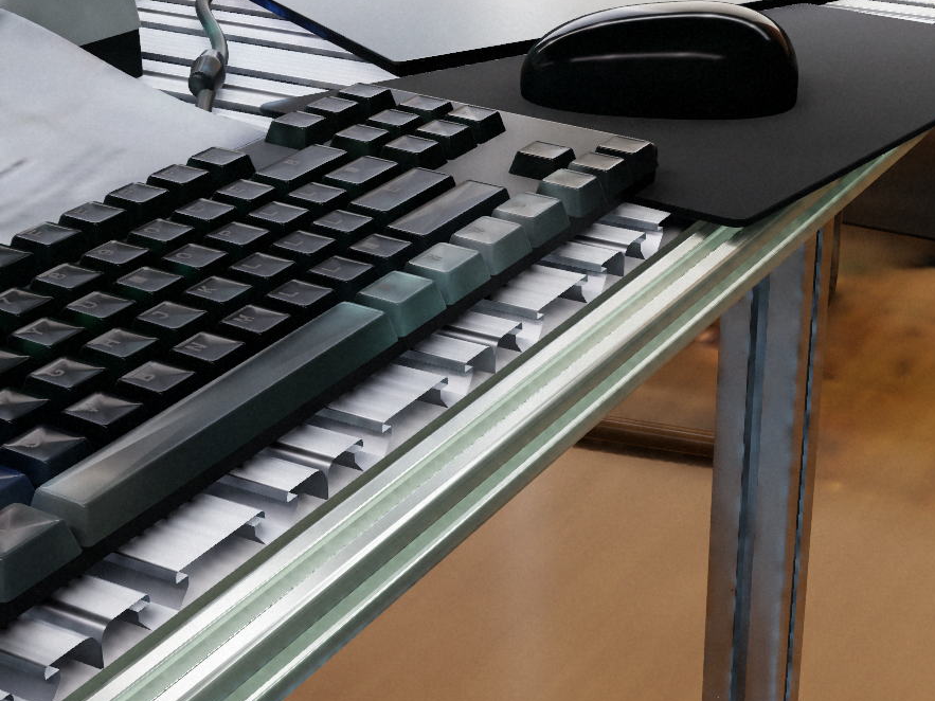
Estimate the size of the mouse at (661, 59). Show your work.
Physical size ≈ 10.2 cm
Edges: (524, 59), (797, 59)
Apparent size = 797 − 524 = 273 px
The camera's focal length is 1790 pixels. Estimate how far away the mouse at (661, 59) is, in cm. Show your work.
Distance from the camera = focal length × physical size ÷ apparent size = 1790 × 10.2 ÷ 273 = 66.9 cm
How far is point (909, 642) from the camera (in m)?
1.66
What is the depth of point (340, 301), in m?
0.46
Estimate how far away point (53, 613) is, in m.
0.37
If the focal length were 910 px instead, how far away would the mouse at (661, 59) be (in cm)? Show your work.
Distance from the camera = focal length × physical size ÷ apparent size = 910 × 10.2 ÷ 273 = 34.0 cm
